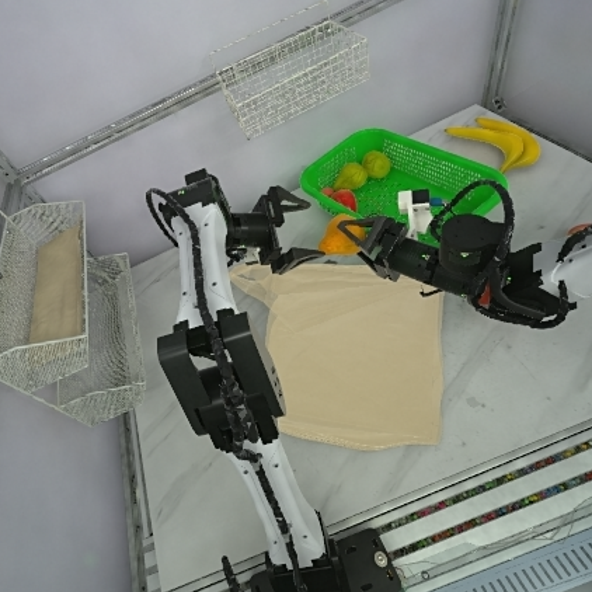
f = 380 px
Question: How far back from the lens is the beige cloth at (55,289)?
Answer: 22.9 inches.

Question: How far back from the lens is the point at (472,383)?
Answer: 29.3 inches.

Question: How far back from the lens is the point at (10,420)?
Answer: 19.4 inches.

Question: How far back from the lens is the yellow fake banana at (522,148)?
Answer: 37.0 inches.

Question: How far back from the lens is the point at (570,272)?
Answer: 20.0 inches.

